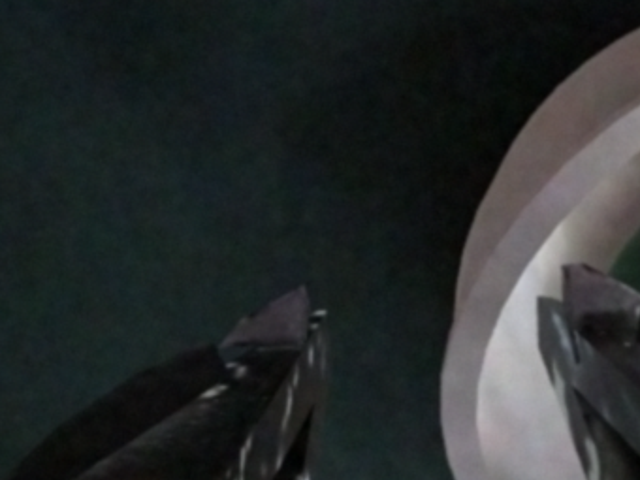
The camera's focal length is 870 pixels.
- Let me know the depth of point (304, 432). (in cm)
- Point (304, 432) sits about 12.6 centimetres away.
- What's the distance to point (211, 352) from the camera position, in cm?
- Its depth is about 10.5 centimetres.
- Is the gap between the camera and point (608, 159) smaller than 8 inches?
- Yep
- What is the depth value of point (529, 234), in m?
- It's 0.114 metres away.
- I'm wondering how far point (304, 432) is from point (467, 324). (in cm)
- ~2.8 centimetres
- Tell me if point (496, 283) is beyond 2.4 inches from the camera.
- Yep
